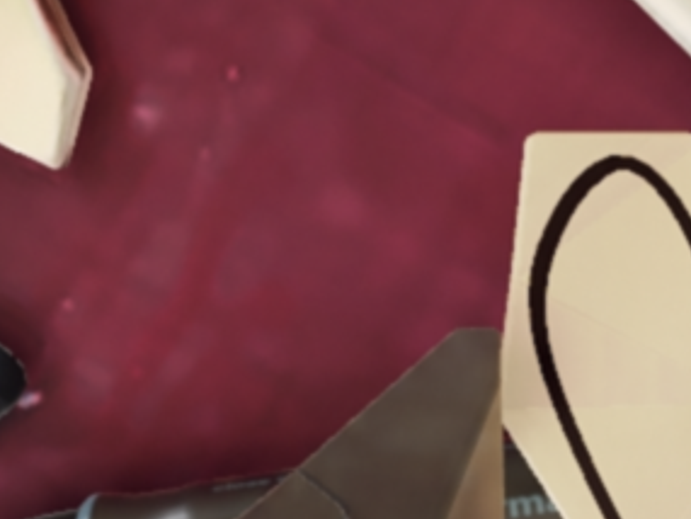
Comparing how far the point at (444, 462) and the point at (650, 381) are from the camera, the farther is the point at (650, 381).
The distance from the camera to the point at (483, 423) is 3.3 inches.
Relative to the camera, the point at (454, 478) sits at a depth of 2.9 inches.
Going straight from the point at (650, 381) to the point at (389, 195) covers 3.0 inches.
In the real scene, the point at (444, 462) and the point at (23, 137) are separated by 4.7 inches, point to point.
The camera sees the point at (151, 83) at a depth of 7.1 inches.
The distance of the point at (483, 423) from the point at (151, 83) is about 4.3 inches.
